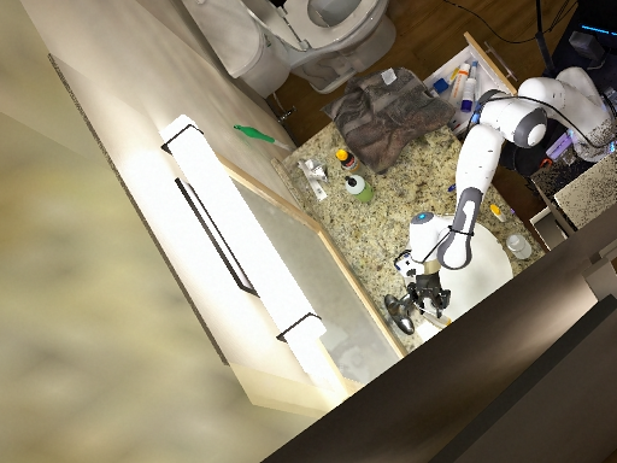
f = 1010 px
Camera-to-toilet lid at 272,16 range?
4.19 m
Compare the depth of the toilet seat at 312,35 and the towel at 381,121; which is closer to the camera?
the towel
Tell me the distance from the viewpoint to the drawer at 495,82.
3.52 m
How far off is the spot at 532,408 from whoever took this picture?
2.11 m
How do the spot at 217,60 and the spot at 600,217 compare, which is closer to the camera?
the spot at 600,217
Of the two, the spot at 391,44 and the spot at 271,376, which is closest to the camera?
the spot at 271,376
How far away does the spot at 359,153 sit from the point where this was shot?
3.52 m
